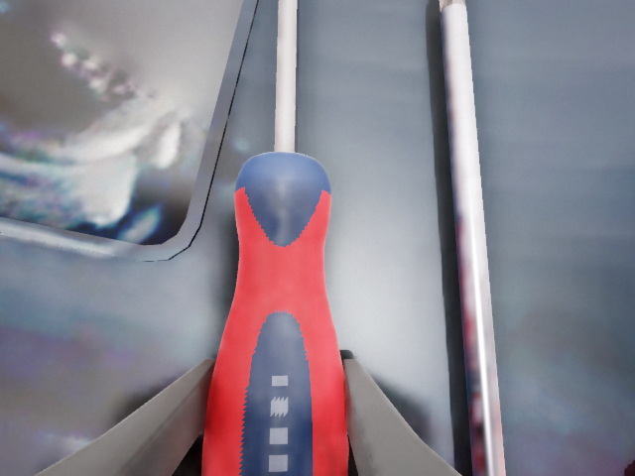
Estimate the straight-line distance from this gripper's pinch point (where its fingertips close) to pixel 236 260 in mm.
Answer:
33

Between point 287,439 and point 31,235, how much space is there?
0.281 ft

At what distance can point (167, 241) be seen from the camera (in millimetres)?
103

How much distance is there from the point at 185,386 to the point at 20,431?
0.194 feet

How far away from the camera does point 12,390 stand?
0.323 feet

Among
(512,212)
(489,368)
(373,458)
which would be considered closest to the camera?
(373,458)

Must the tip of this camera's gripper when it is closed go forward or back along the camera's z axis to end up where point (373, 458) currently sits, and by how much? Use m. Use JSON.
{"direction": "back", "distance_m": 0.040}

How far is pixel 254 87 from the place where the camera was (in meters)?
0.11

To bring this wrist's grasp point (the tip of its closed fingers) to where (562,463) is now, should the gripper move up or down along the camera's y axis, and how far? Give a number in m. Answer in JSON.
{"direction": "down", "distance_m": 0.022}

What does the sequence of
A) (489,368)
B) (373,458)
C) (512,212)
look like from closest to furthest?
(373,458)
(489,368)
(512,212)

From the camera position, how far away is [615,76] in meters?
0.11

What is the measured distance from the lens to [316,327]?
76mm

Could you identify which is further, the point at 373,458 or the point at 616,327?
the point at 616,327

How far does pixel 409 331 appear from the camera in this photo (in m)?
0.10

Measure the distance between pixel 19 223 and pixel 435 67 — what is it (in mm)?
121

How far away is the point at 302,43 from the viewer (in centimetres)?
11.5

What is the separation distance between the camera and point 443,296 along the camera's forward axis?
0.10 m

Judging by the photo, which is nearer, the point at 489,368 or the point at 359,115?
the point at 489,368

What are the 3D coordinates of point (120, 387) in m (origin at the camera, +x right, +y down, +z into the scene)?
(-0.049, 0.037, 0.099)

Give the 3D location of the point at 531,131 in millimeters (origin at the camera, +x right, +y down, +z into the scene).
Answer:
(59, -30, 111)

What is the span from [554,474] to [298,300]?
7.8 cm

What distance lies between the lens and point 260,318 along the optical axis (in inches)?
2.93

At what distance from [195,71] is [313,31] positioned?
3.6 cm

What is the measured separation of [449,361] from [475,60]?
84 mm

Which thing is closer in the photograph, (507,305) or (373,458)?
(373,458)

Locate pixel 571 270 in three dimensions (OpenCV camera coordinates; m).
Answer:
(0.066, 0.008, 0.104)

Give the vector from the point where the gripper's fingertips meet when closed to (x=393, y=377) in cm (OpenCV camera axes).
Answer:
(2.7, 0.2, 1.0)
